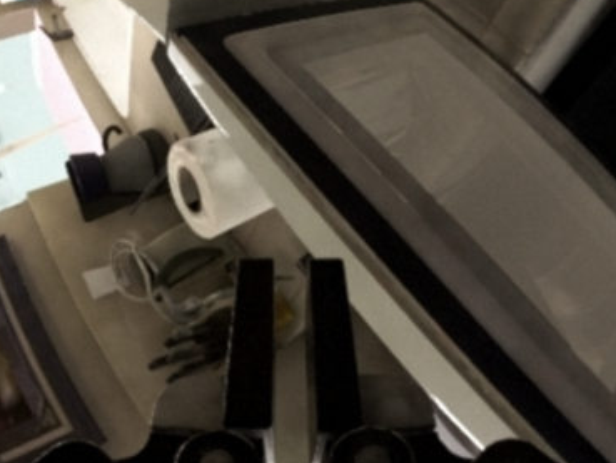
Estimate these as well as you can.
- How far is the coffee maker at pixel (102, 184) from me, looking through this camera, in mm?
- Close to 964 millimeters.
- Estimate how far from the lens the surface at (511, 323) is. Report lengths in mm.
- That's 216 millimeters.
- Out of the surface at (297, 44) and the surface at (162, 386), which is closer in?
- The surface at (297, 44), I think.
- Now find how far the surface at (511, 323) is from the coffee maker at pixel (102, 184). Report lengths in mm.
- Close to 959 millimeters.
- What's the depth to the surface at (296, 196), in mm?
- The camera is 225 millimeters from the surface at (296, 196).
- What distance separates the surface at (426, 279) from the camera, in mm?
- Around 215 millimeters.
- Is the surface at (139, 331) more distant from the camera than 1500 millimeters?
- No
